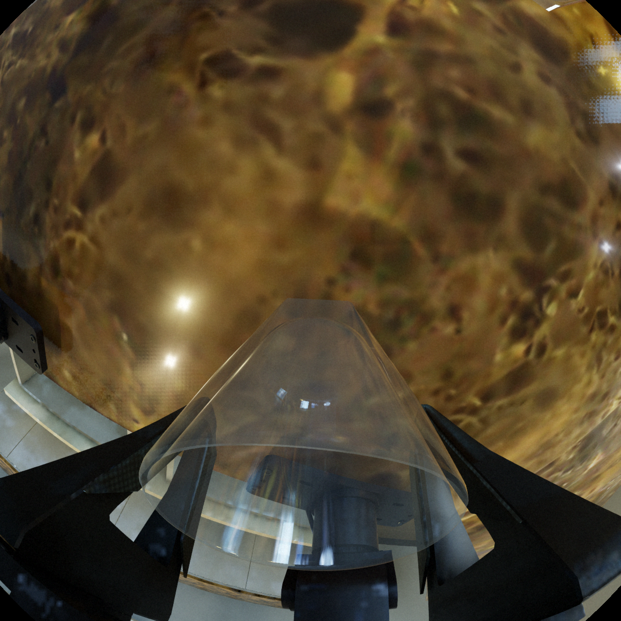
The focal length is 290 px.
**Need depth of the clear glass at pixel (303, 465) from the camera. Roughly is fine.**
10 cm

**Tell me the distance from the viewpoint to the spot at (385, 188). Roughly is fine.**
16 cm

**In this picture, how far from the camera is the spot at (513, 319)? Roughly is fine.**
19 cm

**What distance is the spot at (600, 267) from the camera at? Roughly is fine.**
16 cm

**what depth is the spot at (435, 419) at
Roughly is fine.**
8 cm

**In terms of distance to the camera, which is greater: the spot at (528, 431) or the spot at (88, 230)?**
the spot at (528, 431)

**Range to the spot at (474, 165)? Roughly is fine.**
15 cm

